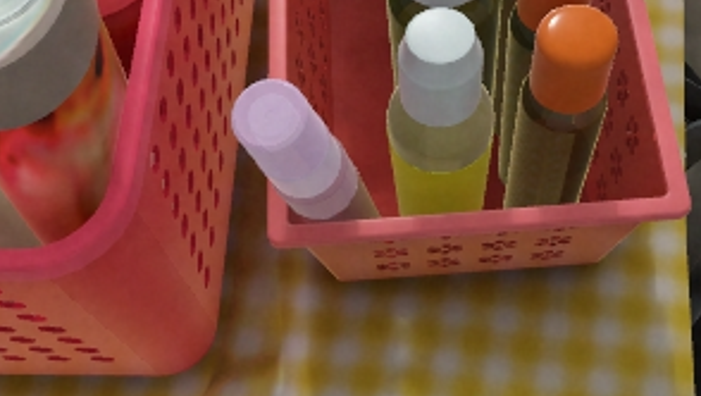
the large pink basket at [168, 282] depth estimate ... 27.1 cm
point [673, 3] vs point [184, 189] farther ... Point [673, 3]
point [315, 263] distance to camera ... 35.6 cm
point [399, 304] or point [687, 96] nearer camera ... Point [399, 304]
